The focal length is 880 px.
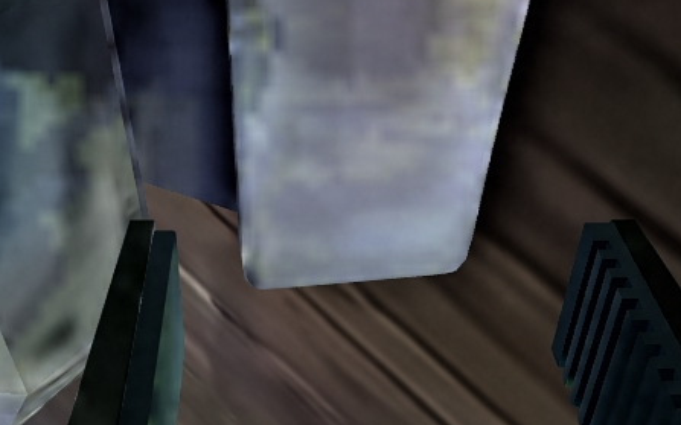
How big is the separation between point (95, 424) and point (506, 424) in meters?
0.18

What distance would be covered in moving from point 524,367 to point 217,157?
0.10 metres

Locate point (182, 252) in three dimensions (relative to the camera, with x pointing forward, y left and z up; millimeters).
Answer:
(320, 59, -15)

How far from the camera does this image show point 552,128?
17.7 cm

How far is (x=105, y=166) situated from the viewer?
0.15 meters

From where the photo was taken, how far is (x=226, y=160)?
0.650ft

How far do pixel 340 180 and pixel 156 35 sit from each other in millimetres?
46

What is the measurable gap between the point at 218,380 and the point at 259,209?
8.08 inches

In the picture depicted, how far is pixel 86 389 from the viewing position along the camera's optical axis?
9.3 centimetres

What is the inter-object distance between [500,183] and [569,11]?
46 mm

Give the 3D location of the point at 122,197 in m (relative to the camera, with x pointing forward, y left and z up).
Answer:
(0.163, 0.041, 0.003)

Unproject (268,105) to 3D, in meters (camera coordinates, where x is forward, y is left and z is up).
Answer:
(0.161, 0.013, 0.020)

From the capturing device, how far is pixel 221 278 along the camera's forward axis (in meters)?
0.31

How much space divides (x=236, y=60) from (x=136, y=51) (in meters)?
0.03

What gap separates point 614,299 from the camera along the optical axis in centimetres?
11.4

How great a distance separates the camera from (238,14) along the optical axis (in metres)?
0.14

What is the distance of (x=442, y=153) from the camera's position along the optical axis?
0.581ft

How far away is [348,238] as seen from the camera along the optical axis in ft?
0.62
